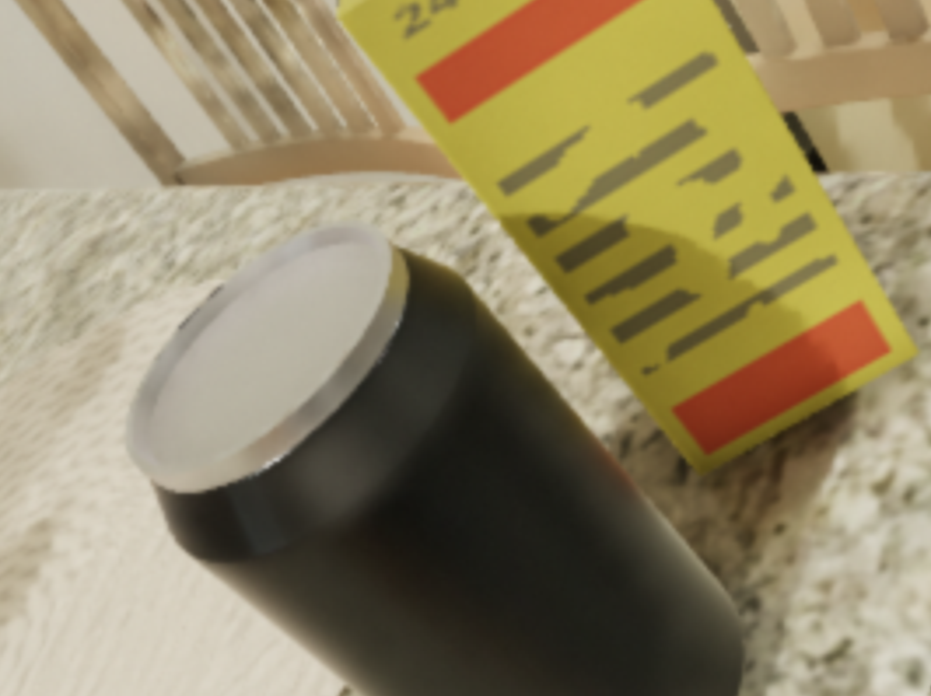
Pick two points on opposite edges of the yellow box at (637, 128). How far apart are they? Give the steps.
Real size ~ 6.0 cm
Endpoints: (493, 215), (748, 62)
Apparent size = sqrt((748 - 493)**2 + (215 - 62)**2) = 297 px
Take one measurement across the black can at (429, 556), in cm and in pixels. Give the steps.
Real size ~ 6.2 cm
Endpoints: (332, 671), (566, 398)
Apparent size = sqrt((566 - 332)**2 + (671 - 398)**2) = 360 px
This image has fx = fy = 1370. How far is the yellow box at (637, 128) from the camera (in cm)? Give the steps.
Distance from the camera = focal length * real size / apparent size = 1370 * 6.0 / 297 = 27.7 cm
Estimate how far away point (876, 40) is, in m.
0.792
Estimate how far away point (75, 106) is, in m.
1.351
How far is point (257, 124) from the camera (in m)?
1.191
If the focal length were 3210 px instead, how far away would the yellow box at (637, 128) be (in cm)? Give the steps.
Distance from the camera = focal length * real size / apparent size = 3210 * 6.0 / 297 = 64.8 cm
